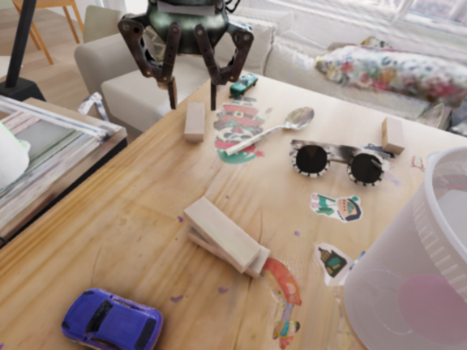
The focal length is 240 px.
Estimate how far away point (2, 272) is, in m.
0.199
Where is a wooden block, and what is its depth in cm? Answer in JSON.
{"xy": [192, 129], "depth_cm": 32.4}
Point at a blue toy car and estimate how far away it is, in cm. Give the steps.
Pixel: (141, 330)
Opposite edges: (68, 308), (157, 340)
Size in the image = √((157 − 68)² + (340 − 308)²) = 95 px
Actual size ≈ 6.8 cm
Depth = focal length × actual size ÷ size in the image = 240 × 6.8 ÷ 95 = 17.2 cm
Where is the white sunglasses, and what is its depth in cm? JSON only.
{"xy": [314, 166], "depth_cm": 30.5}
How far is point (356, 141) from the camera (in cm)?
36.8
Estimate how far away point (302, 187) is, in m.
0.295
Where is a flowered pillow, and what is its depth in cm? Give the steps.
Pixel: (419, 66)
Opposite edges: (394, 93), (404, 50)
Size in the image = √((404 − 394)² + (93 − 50)²) = 44 px
Actual size ≈ 21.4 cm
Depth = focal length × actual size ÷ size in the image = 240 × 21.4 ÷ 44 = 116.7 cm
